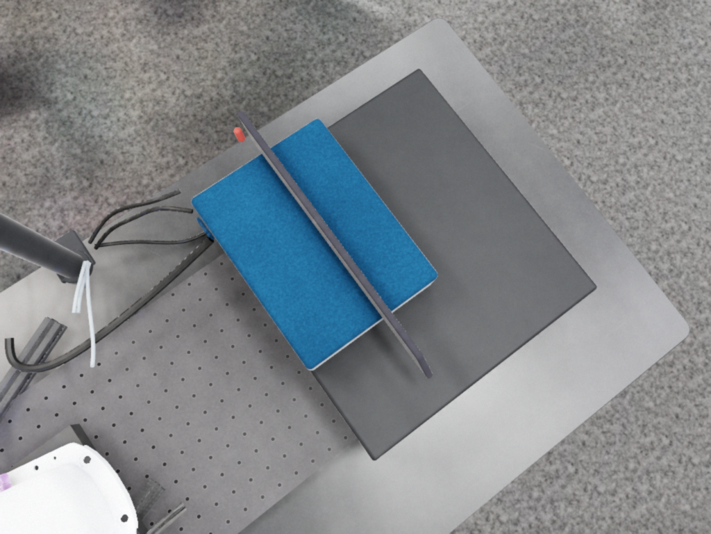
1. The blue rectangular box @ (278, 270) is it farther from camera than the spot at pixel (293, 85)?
no
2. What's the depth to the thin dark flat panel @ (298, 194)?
About 598 mm.
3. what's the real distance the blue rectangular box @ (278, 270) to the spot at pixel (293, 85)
~1160 mm
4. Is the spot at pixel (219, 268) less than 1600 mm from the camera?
yes
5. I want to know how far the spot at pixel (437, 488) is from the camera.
Its depth is about 723 mm.
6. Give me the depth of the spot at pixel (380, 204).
It's about 625 mm away.
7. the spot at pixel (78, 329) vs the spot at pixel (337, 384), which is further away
The spot at pixel (78, 329), I'd say.
